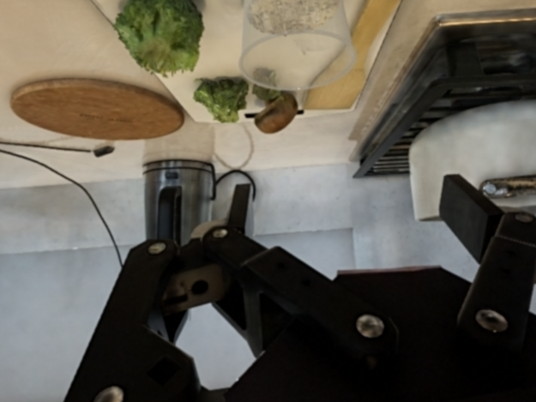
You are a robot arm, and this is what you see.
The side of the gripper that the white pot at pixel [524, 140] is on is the right.
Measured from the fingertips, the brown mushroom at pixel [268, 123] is 8.9 in away.
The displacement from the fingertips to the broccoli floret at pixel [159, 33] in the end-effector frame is 4.1 in to the left, 2.6 in up and 3.5 in forward.
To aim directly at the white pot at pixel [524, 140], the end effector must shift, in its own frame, down.
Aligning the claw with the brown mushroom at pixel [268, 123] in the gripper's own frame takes 1.7 in to the left and 1.2 in down.
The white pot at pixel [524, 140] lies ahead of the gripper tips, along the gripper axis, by 6.0 in.
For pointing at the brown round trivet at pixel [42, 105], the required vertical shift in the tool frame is down.
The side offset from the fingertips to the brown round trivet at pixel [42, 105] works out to 11.4 in to the left.
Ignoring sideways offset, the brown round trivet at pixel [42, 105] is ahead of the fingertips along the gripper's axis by 9.6 in.
